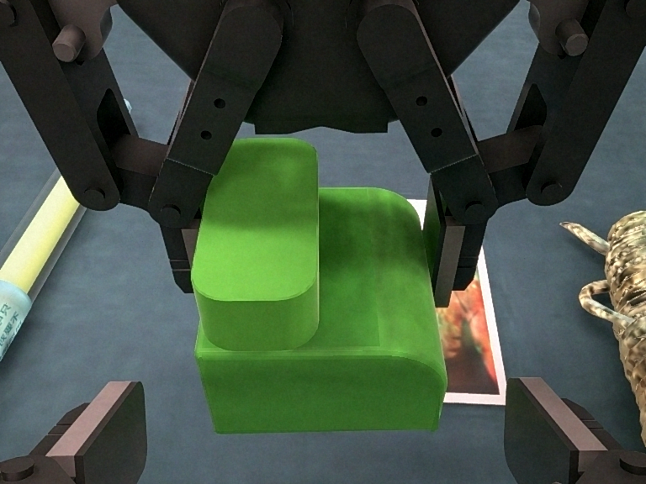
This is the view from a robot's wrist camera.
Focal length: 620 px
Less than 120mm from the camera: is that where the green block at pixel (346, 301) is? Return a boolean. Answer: False
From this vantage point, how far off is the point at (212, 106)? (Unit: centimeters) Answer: 13.2cm
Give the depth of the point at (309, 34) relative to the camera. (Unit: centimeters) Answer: 12.7cm
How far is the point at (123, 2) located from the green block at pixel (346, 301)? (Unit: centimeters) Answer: 8.5cm
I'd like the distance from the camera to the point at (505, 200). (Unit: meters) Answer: 0.164m
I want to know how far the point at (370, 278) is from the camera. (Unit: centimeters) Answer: 16.3cm
